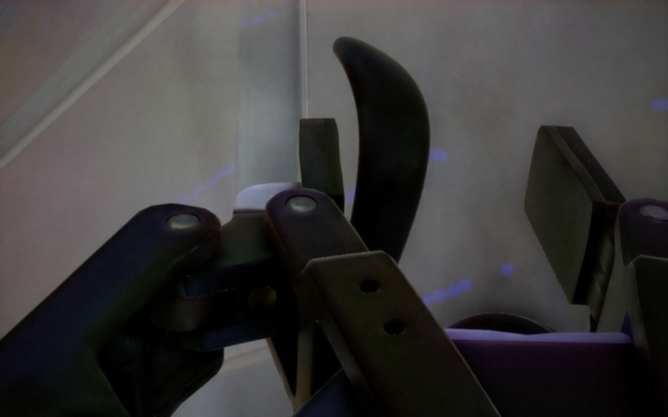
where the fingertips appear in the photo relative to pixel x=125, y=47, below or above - below
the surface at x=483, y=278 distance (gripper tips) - 59 millimeters
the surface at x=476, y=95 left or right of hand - right
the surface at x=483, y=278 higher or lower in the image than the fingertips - lower
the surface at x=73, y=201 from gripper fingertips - 340 millimeters
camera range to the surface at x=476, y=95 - 238 millimeters
